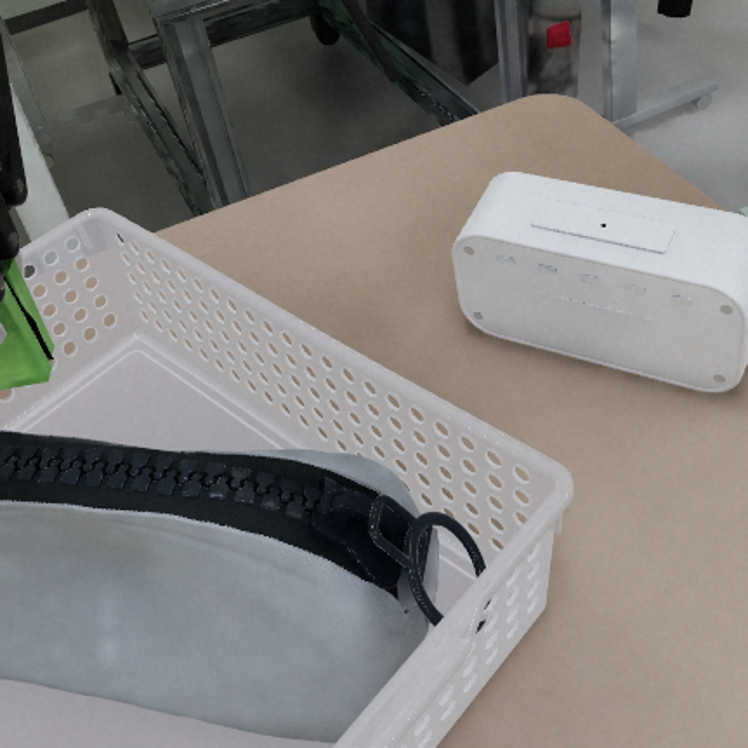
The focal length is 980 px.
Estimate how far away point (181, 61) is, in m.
1.40
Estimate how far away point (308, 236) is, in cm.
56.8
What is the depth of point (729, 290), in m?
0.40
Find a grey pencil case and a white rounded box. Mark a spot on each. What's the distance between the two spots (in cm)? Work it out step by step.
Grey pencil case: at (151, 622), depth ≈ 34.5 cm
White rounded box: at (634, 287), depth ≈ 41.8 cm
Gap across the image ≈ 21.7 cm
Depth gap = 41.8 - 34.5 = 7.3 cm
Total distance = √(gap across the image² + depth gap²) = √(21.7² + 7.3²) = 22.9 cm
